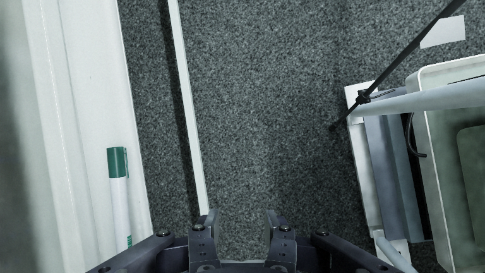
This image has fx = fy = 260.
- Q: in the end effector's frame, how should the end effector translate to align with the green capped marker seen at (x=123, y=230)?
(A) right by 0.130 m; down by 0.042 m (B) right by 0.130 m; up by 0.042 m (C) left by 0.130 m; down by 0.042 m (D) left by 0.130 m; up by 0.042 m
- (C) left by 0.130 m; down by 0.042 m
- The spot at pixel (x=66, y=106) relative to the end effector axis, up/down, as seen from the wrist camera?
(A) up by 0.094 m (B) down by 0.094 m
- (A) up by 0.094 m
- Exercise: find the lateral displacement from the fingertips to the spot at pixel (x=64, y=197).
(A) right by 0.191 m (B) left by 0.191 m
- (B) left by 0.191 m
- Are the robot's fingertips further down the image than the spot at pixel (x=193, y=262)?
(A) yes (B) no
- (B) no
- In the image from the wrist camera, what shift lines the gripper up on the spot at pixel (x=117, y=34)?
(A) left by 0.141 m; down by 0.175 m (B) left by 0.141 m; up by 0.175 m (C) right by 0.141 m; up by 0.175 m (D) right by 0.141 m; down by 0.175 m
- (B) left by 0.141 m; up by 0.175 m
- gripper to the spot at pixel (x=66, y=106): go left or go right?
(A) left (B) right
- (A) left
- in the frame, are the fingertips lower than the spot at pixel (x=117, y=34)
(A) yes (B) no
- (A) yes
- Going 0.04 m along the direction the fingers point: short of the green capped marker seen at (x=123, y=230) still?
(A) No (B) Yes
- (B) Yes
